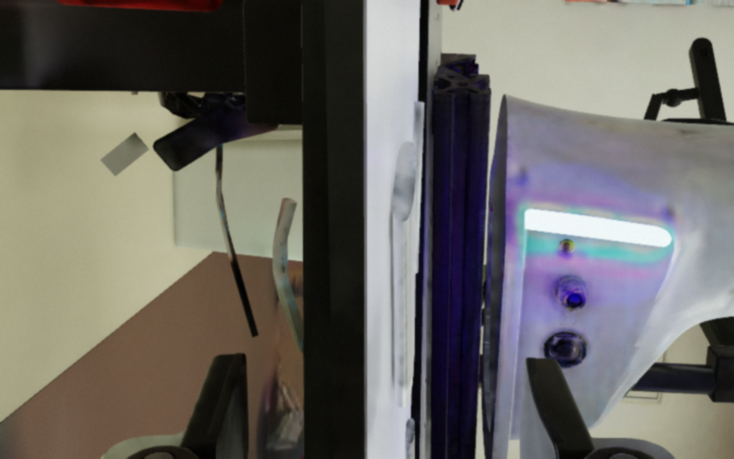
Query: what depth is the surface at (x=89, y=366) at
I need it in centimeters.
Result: Its depth is about 186.8 cm.
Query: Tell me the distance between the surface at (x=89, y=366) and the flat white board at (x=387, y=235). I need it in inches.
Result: ~71.4 in
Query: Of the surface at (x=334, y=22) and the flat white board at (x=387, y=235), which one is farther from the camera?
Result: The flat white board at (x=387, y=235) lies farther out.
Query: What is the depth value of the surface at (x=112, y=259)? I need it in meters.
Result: Estimated at 1.974 m.
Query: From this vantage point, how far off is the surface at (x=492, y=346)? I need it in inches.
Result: 21.6 in from the camera.
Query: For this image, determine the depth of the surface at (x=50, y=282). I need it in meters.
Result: Depth: 1.673 m.
